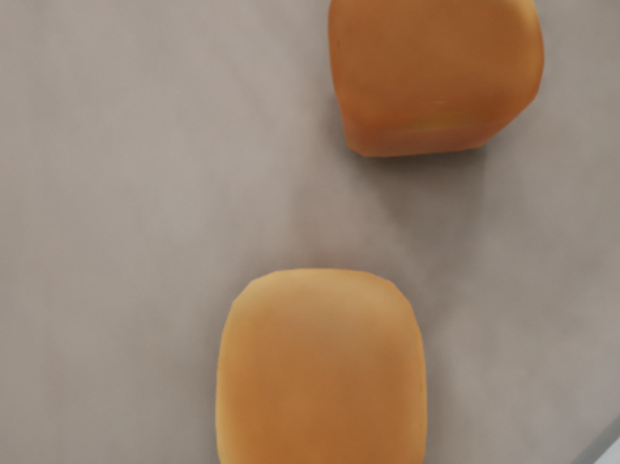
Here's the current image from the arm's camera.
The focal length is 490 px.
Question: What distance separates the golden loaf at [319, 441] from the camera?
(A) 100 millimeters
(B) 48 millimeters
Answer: (A) 100 millimeters

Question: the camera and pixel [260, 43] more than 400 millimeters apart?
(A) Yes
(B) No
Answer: (B) No

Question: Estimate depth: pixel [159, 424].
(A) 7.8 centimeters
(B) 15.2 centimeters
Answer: (B) 15.2 centimeters

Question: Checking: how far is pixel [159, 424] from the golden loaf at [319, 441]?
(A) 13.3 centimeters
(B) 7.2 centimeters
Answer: (B) 7.2 centimeters

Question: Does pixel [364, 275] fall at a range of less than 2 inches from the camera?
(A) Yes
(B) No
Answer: (B) No

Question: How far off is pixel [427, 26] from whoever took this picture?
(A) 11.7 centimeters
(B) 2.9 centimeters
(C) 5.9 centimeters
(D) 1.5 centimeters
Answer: (A) 11.7 centimeters

